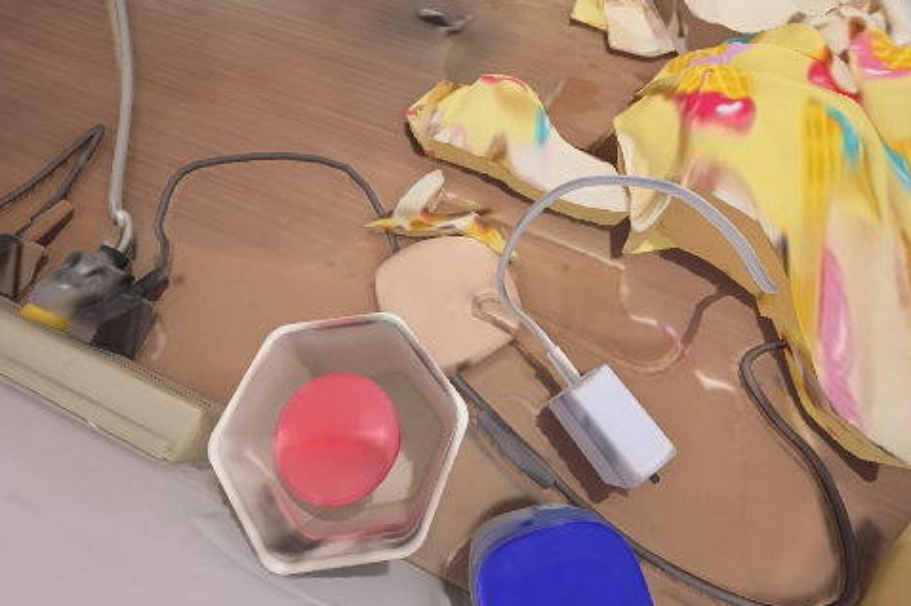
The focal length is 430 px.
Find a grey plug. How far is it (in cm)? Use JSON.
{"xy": [58, 292], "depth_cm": 22.5}
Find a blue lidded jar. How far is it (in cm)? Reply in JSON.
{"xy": [553, 511], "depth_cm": 17.6}
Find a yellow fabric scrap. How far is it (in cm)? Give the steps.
Position in the image: (536, 162)
Edges: (495, 178), (532, 91)
Apparent size = sqrt((532 - 495)**2 + (178 - 91)**2) = 95 px
Physical size ~ 5.6 cm
Distance from the camera = focal length * physical size / apparent size = 430 * 5.6 / 95 = 25.3 cm
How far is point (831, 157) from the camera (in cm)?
21.9
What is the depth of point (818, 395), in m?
0.217
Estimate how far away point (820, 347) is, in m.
0.219
